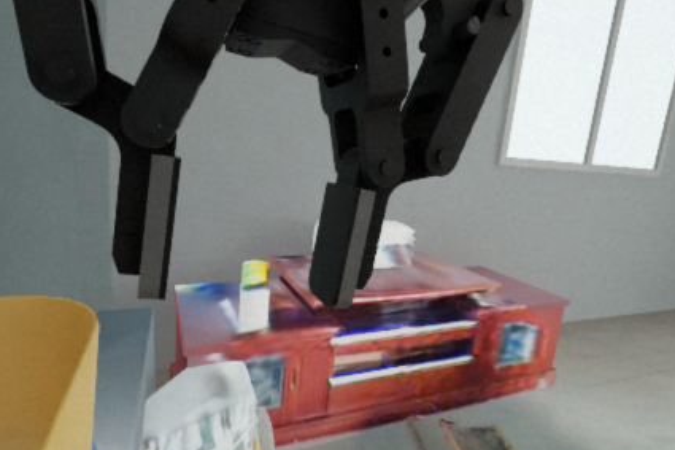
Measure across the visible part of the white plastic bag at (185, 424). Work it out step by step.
True size: about 23.1 cm
Opposite edges: (143, 437), (255, 404)
Size in pixels = sqrt((255 - 143)^2 + (437 - 404)^2) = 117 px
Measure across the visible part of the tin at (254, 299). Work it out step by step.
True size: about 20.4 cm
Opposite edges: (253, 327), (256, 260)
Size in pixels = sqrt((256 - 253)^2 + (327 - 260)^2) = 67 px
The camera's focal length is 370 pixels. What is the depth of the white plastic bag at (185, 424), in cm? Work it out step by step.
Distance from the camera = focal length * true size / size in pixels = 370 * 23.1 / 117 = 73.1 cm
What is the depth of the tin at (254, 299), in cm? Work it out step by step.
Distance from the camera = focal length * true size / size in pixels = 370 * 20.4 / 67 = 112.7 cm
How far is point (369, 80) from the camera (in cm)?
9.5
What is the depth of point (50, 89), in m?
0.078
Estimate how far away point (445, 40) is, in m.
0.114
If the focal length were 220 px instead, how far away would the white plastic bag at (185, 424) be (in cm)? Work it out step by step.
Distance from the camera = focal length * true size / size in pixels = 220 * 23.1 / 117 = 43.4 cm
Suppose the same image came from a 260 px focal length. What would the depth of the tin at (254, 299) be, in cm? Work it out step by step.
Distance from the camera = focal length * true size / size in pixels = 260 * 20.4 / 67 = 79.2 cm
